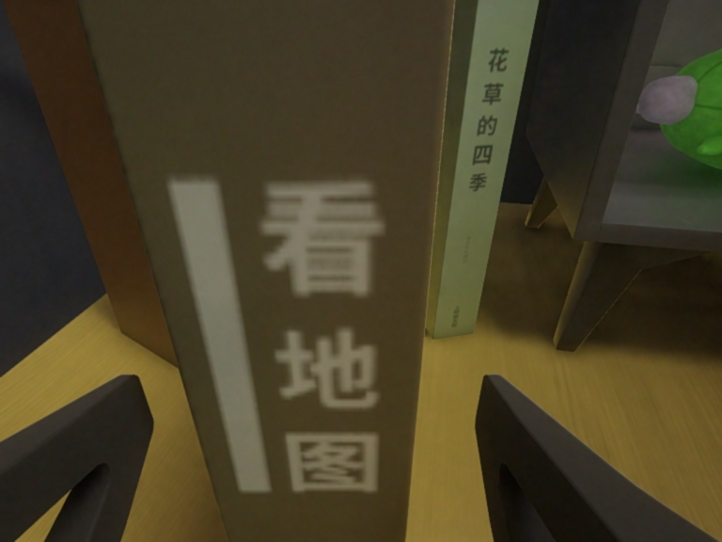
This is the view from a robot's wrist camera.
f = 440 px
> If you stretched a string from the point at column 147, row 330 straight to the point at column 465, row 423, how long would it be? Use centimetres. Format: JSON
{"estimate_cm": 27.4}
> If you stretched a string from the point at column 405, row 461 straight to the point at column 568, row 522, how long would it be? Use centimetres. Format: JSON
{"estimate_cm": 3.5}
> If you stretched a string from the point at column 497, row 472 straight to the point at column 118, row 239, how long would it be? Use centimetres. Format: JSON
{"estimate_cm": 33.8}
> the point at column 405, row 461 further than 20 cm from cam
Format: JSON
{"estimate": false}
> What's the camera-distance offset of the point at column 147, row 330 beyond the point at column 568, row 522? Use centimetres. Format: JSON
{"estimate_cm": 33.1}
